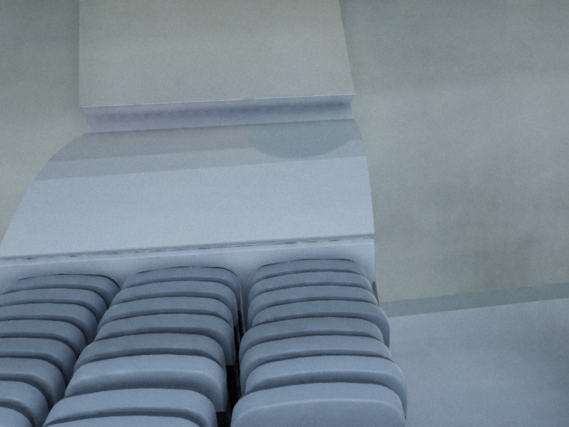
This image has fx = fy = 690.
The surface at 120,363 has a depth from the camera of 15 centimeters.
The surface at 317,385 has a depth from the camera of 13 centimeters.
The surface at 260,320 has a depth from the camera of 16 centimeters.
